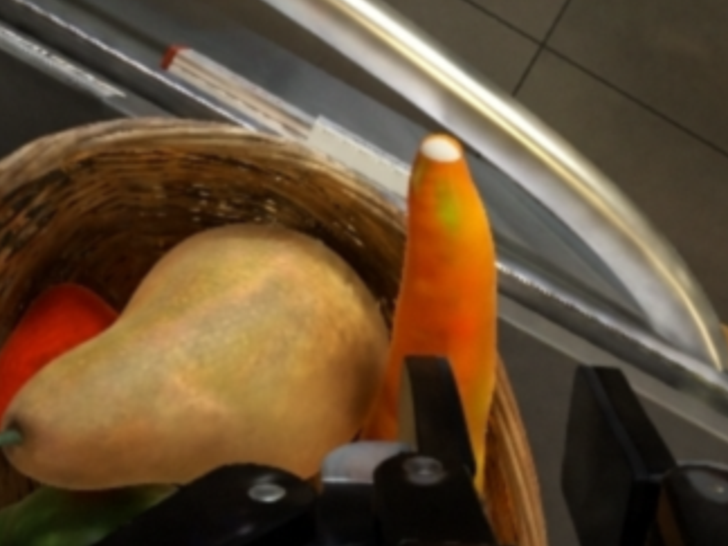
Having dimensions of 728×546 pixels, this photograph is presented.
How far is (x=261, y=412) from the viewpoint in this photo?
230 millimetres

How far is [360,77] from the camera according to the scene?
3.747 feet

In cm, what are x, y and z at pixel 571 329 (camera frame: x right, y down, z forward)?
(7.0, 1.9, 36.0)

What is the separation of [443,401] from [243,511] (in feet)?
0.14

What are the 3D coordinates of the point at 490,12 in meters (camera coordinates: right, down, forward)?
(0.134, -0.275, 1.129)

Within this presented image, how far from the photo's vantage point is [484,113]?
37.7 cm

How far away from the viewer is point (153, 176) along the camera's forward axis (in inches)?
10.59

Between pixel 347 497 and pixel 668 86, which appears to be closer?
pixel 347 497

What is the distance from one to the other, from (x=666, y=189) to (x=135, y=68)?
93.5 centimetres

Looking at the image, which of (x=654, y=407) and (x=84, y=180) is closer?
(x=84, y=180)

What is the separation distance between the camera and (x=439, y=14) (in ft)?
3.70

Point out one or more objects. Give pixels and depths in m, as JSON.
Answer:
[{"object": "yellow pear", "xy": [189, 367], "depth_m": 0.221}]

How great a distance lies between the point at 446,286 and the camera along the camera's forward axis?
0.22m

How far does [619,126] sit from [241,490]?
1.10 meters

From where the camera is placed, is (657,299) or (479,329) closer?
(479,329)

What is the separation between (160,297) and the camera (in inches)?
9.22

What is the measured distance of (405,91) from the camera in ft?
1.25
